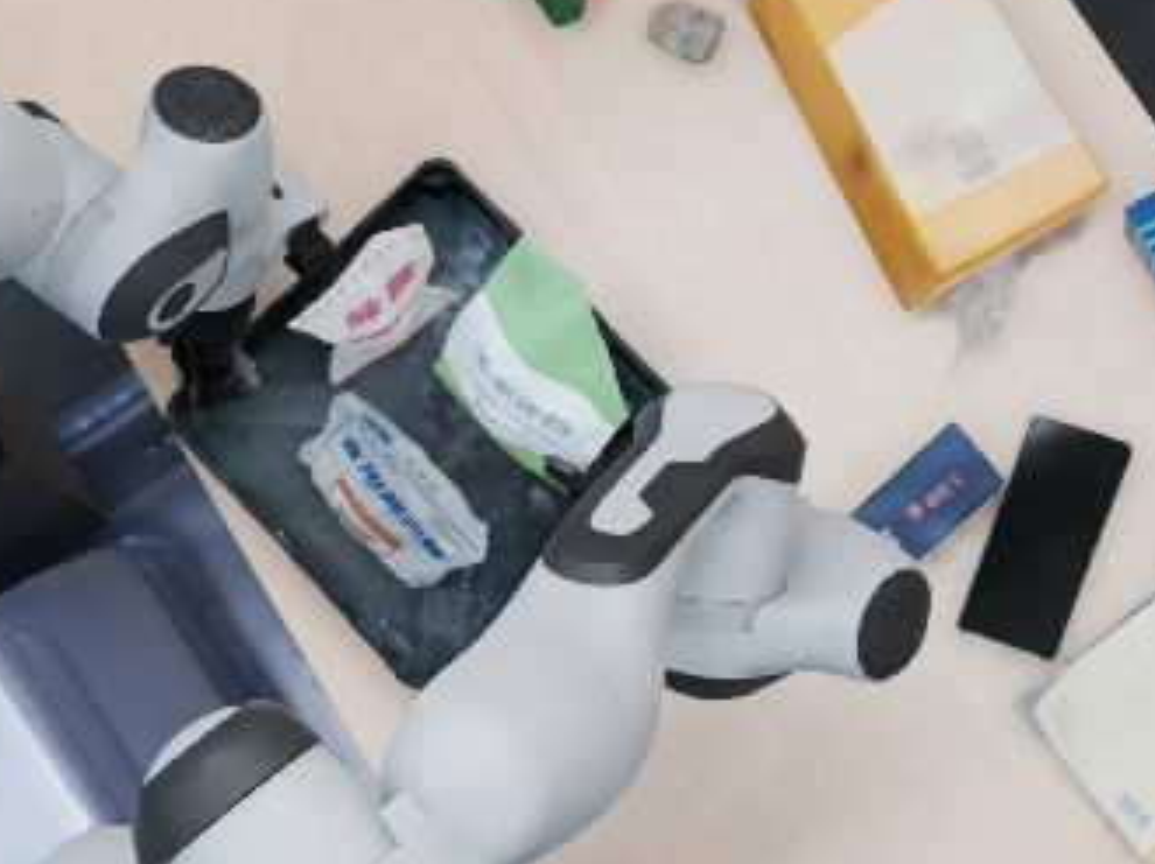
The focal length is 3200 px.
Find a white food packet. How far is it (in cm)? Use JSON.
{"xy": [404, 529], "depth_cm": 216.9}
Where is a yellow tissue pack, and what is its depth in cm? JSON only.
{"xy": [922, 162], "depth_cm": 218.8}
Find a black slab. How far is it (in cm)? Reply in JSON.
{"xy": [1030, 512], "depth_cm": 219.4}
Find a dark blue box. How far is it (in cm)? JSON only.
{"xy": [922, 501], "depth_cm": 217.9}
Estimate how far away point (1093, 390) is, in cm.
221.4
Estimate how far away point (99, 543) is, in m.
2.698
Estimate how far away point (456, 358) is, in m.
2.140
